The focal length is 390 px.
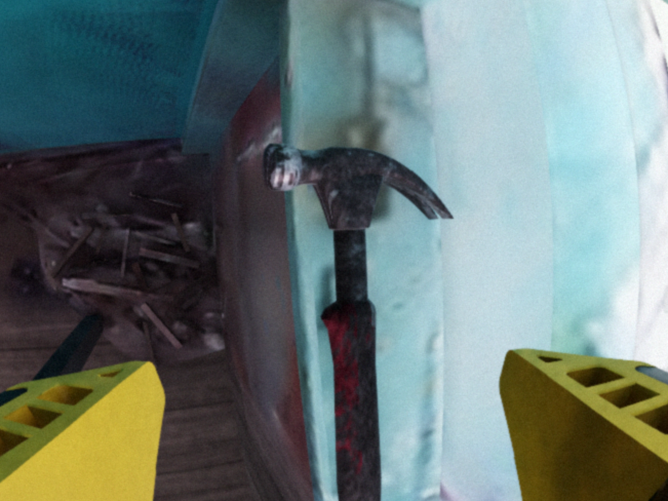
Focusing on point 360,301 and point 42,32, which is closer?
point 360,301

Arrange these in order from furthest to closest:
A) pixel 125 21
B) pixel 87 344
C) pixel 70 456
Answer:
pixel 87 344 > pixel 125 21 > pixel 70 456

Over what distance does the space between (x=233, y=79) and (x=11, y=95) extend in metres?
0.36

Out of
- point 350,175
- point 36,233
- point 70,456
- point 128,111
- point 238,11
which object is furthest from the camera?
point 36,233

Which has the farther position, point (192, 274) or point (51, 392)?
point (192, 274)

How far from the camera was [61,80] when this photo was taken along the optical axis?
0.42 m

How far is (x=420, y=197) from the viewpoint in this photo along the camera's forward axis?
276mm

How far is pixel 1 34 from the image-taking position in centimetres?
25.9

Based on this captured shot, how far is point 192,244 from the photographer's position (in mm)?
947

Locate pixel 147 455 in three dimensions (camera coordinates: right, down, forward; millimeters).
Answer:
(-46, 50, 80)

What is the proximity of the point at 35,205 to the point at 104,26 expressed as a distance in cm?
70.4

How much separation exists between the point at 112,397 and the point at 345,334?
0.18m

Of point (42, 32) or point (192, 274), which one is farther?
point (192, 274)

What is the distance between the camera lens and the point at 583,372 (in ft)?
0.23

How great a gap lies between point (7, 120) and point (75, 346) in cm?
43.2

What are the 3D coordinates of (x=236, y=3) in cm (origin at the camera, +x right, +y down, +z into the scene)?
(-8.1, -19.8, 26.7)

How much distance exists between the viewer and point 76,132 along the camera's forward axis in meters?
0.70

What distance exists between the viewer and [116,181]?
2.818 feet

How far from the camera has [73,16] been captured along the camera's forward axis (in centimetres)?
28.1

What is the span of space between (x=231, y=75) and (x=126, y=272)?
0.65 meters

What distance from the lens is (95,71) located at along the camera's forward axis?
1.395 ft

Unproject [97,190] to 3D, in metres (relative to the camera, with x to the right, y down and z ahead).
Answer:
(-0.584, -0.141, 0.842)

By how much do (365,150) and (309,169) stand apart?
0.04 m
